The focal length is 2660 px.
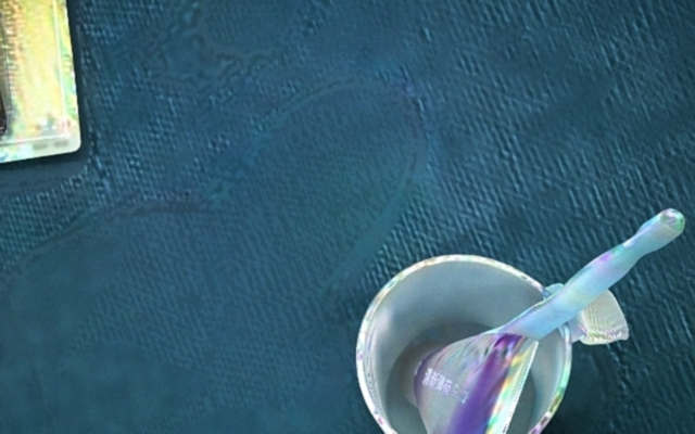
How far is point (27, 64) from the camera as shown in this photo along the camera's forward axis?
1.152 metres

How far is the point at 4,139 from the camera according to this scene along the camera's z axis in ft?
3.757

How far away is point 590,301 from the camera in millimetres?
1001

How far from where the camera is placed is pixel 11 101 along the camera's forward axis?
1.149 metres

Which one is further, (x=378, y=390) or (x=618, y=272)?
(x=378, y=390)

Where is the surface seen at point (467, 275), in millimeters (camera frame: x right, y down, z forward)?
(47, 23, 1047)

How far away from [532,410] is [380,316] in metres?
0.105

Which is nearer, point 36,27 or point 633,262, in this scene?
point 633,262

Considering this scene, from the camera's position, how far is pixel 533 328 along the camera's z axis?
1025 mm

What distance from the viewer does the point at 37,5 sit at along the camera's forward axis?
115.7 centimetres

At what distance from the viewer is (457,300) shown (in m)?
1.085

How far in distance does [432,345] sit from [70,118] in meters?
0.188

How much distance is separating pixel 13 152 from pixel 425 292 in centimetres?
20.1

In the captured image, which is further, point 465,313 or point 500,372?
point 465,313

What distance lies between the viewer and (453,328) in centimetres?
112.0

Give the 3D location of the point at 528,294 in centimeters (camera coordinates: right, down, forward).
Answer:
(7.1, 3.0, 103.8)

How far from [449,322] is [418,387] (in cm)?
5.8
